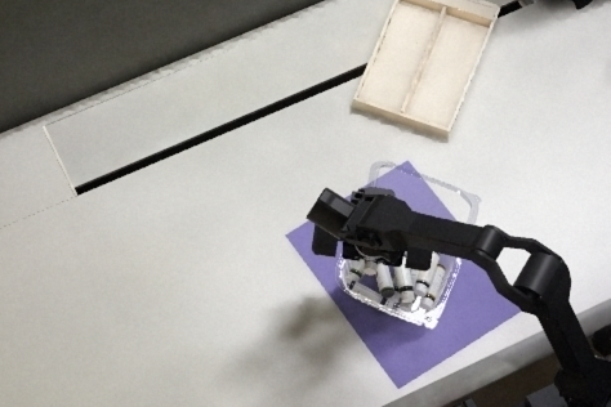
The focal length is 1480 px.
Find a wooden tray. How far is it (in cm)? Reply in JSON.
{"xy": [417, 57], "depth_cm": 267.9}
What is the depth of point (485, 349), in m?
2.390
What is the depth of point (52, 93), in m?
2.606
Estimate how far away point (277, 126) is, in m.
2.619
